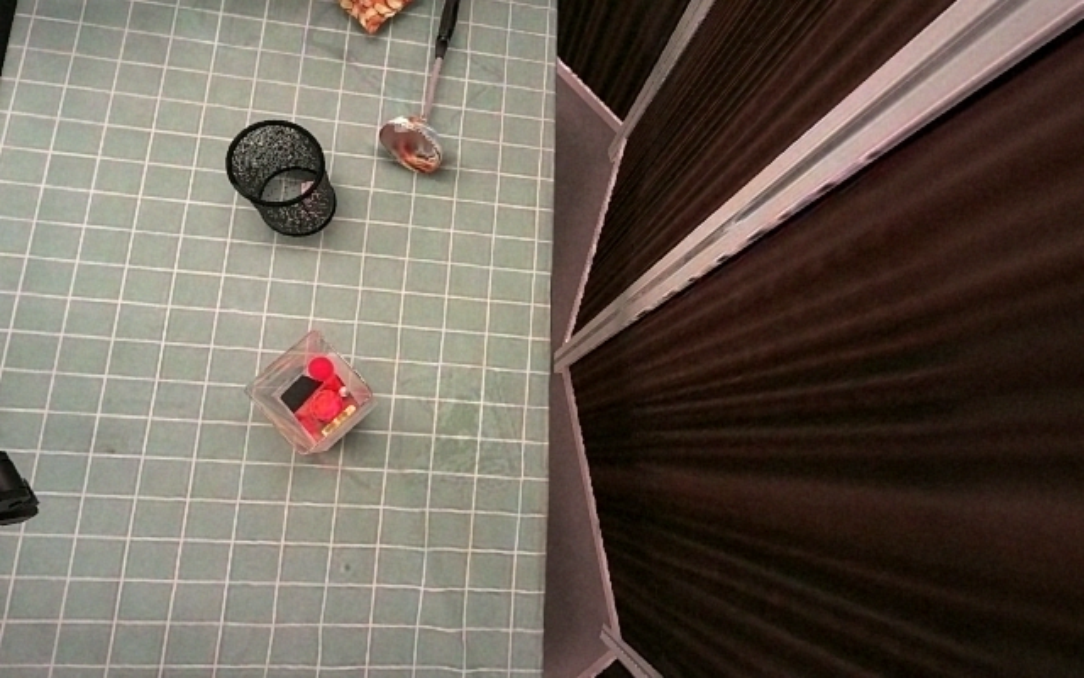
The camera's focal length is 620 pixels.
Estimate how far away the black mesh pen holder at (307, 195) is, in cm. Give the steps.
True size ≈ 12.5 cm
Edge pixels: (244, 128), (328, 222)
Apparent size = √((328 − 244)² + (222 − 128)²) = 126 px
Distance from the camera = focal length × true size / apparent size = 620 × 12.5 / 126 = 61.5 cm
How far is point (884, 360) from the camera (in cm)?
42.3
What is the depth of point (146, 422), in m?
0.620
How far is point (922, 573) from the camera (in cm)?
42.4
